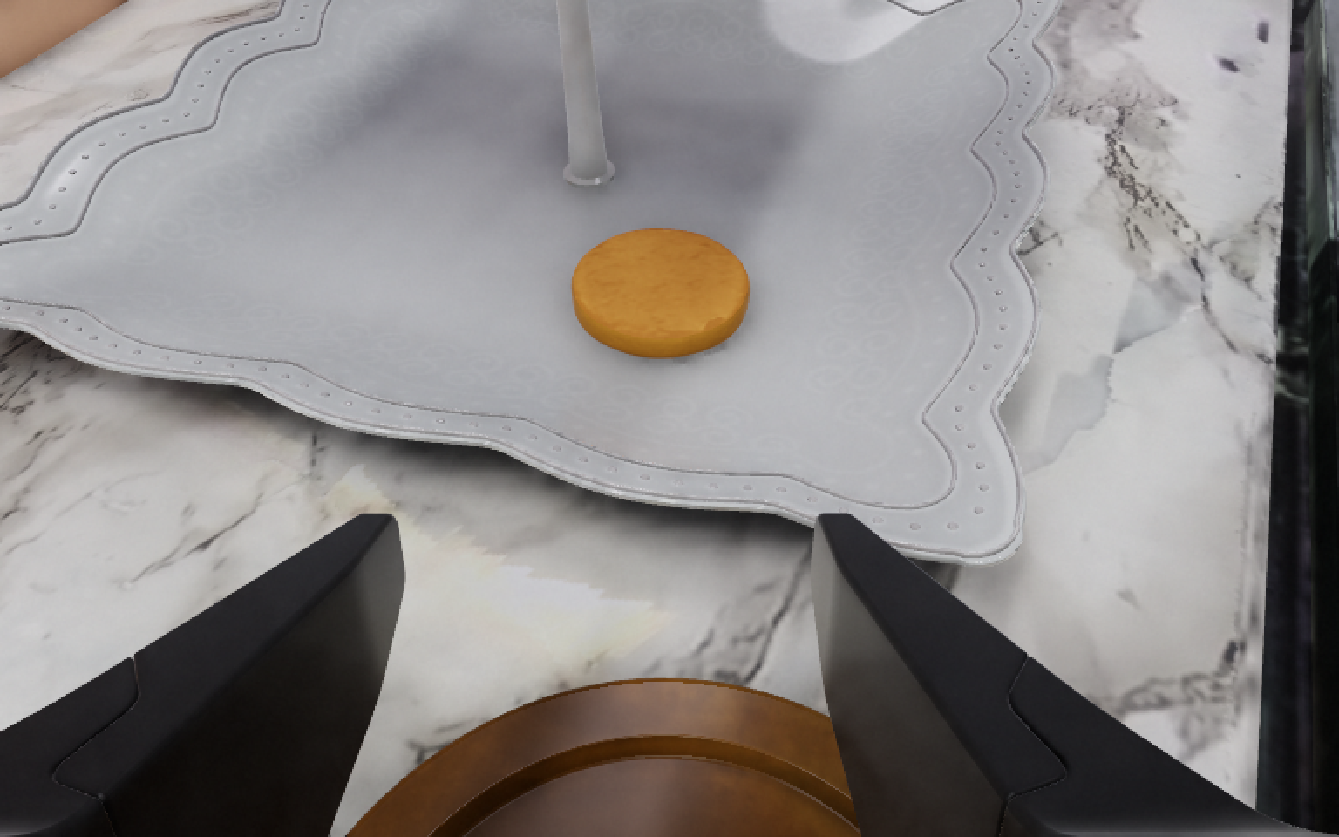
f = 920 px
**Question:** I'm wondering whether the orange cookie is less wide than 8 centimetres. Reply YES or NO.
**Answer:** YES.

